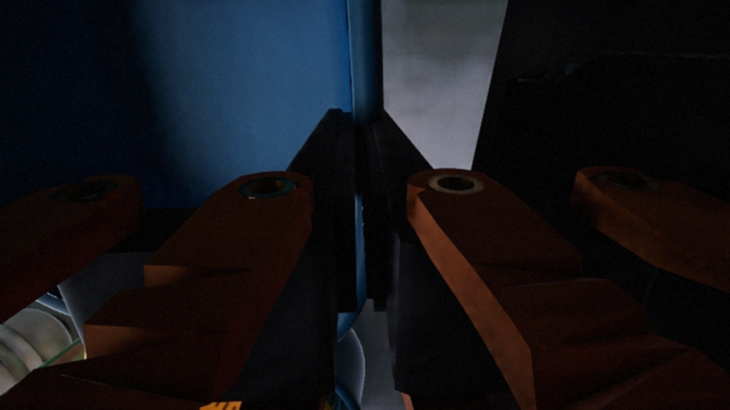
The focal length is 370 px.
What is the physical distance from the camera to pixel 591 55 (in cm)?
58.0

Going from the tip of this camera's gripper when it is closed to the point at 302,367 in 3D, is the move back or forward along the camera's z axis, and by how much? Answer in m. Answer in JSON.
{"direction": "back", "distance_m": 0.065}

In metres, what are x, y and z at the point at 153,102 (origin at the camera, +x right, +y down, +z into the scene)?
(-0.122, -0.059, 0.213)

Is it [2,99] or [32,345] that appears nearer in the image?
[2,99]

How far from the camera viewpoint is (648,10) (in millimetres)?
732

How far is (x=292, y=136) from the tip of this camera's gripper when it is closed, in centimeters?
9.4

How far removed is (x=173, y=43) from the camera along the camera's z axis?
0.19 metres

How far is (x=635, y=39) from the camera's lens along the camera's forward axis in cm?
75.7

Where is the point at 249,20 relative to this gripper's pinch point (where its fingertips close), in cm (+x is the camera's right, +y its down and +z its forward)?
(-5.3, -7.1, 6.7)

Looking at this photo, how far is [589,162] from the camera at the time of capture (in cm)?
51.5

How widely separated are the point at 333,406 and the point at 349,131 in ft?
0.85

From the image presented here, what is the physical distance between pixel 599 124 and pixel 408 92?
37.0cm

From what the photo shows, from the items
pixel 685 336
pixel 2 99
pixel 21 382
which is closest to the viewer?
pixel 21 382

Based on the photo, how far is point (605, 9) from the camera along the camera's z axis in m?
0.75

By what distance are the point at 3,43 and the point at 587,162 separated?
591 mm

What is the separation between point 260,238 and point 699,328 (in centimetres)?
43.0

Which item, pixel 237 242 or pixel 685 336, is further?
pixel 685 336

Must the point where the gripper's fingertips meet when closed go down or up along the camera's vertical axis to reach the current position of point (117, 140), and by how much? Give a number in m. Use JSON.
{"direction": "up", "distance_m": 0.020}

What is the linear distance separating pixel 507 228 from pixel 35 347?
0.66 metres

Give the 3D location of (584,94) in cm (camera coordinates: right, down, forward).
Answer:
(28.8, -14.5, 48.4)

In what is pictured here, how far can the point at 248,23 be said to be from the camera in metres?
0.18

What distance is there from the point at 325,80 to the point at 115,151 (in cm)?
13.5

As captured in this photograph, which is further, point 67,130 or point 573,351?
point 67,130

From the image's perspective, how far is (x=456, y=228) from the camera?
3.1cm

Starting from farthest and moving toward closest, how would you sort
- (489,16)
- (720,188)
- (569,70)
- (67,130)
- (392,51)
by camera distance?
(569,70) → (720,188) → (392,51) → (489,16) → (67,130)

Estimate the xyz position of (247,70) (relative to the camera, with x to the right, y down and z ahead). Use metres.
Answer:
(-0.060, -0.068, 0.187)

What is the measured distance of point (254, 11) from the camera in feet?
0.57
